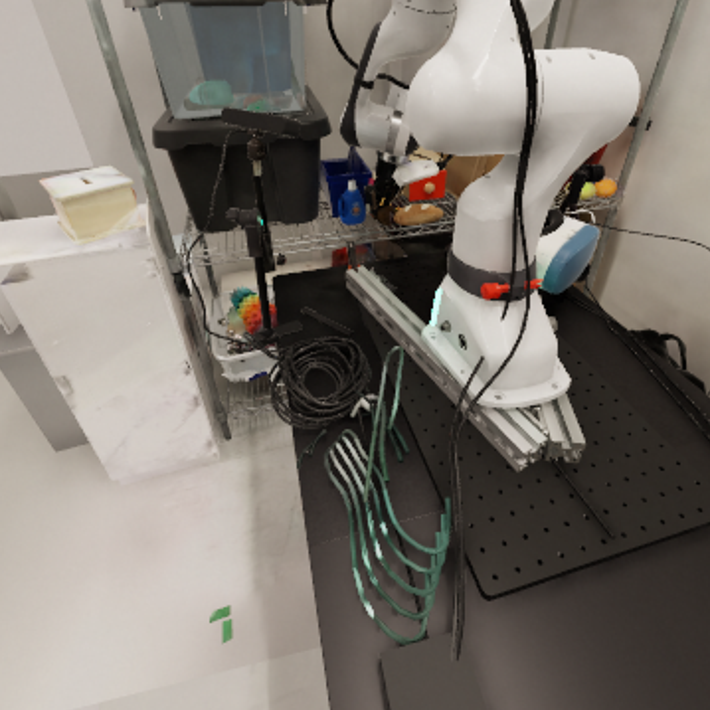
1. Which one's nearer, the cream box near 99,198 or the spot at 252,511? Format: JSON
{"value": "cream box near 99,198"}
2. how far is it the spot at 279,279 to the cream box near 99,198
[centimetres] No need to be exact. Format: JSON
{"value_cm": 42}
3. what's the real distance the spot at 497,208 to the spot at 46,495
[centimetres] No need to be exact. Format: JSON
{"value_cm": 158}
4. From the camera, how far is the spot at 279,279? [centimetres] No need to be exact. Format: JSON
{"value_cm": 88}
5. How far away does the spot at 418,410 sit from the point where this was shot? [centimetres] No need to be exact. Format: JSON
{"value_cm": 61}
